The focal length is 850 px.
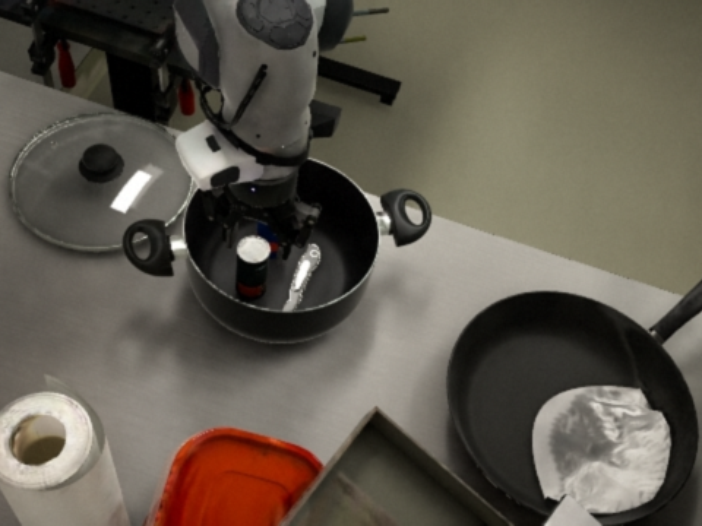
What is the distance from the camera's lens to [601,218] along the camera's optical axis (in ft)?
8.199

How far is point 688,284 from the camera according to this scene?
2402 millimetres

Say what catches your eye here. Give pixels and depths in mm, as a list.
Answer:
- frying pan (531,347): 1121 mm
- small black shaker (256,253): 1041 mm
- white cloth (622,455): 1027 mm
- white paper towel roll (28,447): 728 mm

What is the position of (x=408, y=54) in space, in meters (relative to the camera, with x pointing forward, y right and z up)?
(2.794, 0.189, 0.683)

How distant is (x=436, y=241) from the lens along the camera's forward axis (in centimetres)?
120.4

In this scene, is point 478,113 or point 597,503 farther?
point 478,113

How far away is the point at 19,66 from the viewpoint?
210.6 cm

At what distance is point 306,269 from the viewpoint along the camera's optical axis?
44.43 inches

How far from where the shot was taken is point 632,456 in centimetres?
102.7

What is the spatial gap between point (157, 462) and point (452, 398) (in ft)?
1.151

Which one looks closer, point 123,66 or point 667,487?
point 667,487

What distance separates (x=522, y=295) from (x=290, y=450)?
437 millimetres

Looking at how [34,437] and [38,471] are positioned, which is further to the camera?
[34,437]

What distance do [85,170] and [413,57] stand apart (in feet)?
5.964

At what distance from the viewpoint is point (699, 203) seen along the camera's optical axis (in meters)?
2.586

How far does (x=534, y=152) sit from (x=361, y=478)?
1.982 m

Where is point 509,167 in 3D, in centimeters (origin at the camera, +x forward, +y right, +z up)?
(256.7, 47.8, 28.8)

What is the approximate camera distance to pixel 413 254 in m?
1.185
